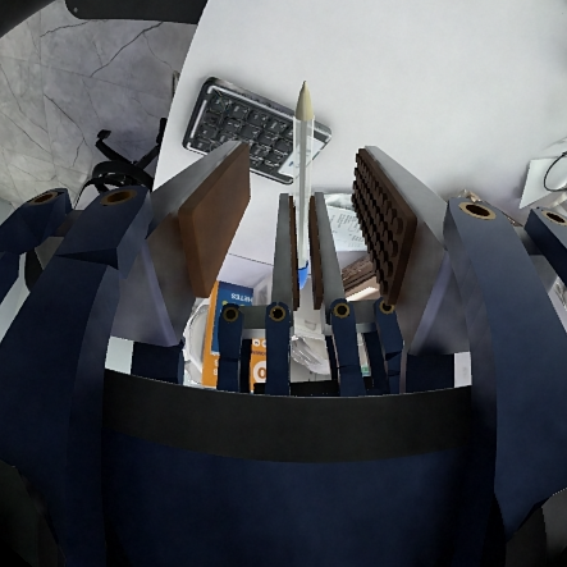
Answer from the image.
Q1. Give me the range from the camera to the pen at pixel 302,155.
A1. 11.0 cm

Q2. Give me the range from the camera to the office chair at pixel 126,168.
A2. 114.4 cm

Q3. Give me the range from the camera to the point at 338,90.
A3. 22.7 cm

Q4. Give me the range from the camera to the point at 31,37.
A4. 63.1 cm

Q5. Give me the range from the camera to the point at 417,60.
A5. 18.5 cm

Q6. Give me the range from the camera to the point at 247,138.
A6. 27.2 cm

